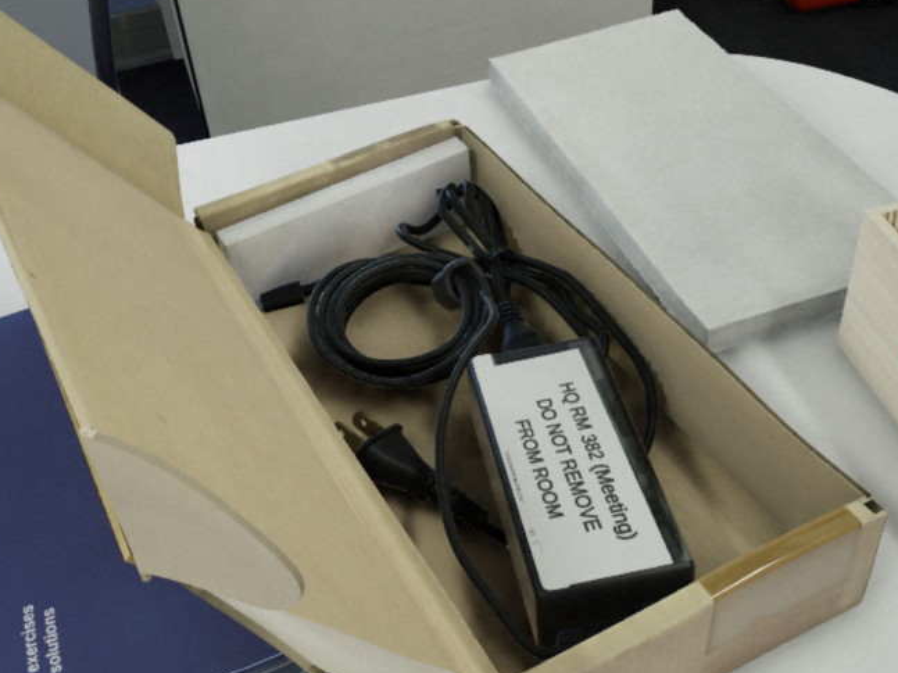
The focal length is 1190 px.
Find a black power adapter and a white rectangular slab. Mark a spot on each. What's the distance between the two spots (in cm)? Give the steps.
Black power adapter: pixel (618, 527), depth ≈ 35.0 cm
White rectangular slab: pixel (757, 231), depth ≈ 48.3 cm
Difference across the image ≈ 13.2 cm
Depth difference = 48.3 − 35.0 = 13.3 cm
Distance = √(difference across the image² + depth difference²) = √(13.2² + 13.3²) = 18.7 cm
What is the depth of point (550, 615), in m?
0.341
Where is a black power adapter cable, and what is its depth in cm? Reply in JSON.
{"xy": [440, 428], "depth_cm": 39.6}
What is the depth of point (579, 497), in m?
0.360
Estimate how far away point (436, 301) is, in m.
0.490
